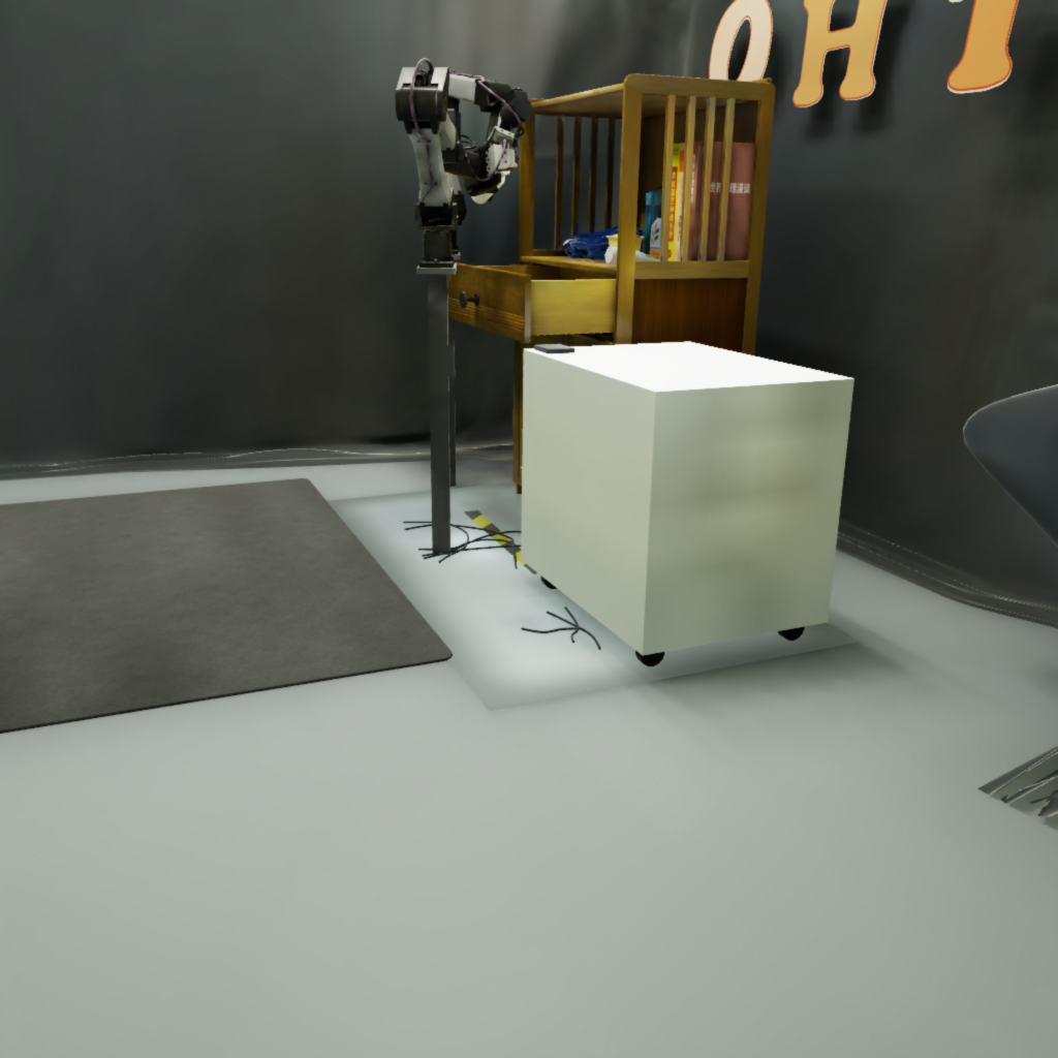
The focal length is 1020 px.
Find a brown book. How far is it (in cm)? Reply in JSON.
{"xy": [736, 229], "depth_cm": 230.4}
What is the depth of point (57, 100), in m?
2.856
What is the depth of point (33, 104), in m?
2.834
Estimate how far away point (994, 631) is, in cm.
199.3
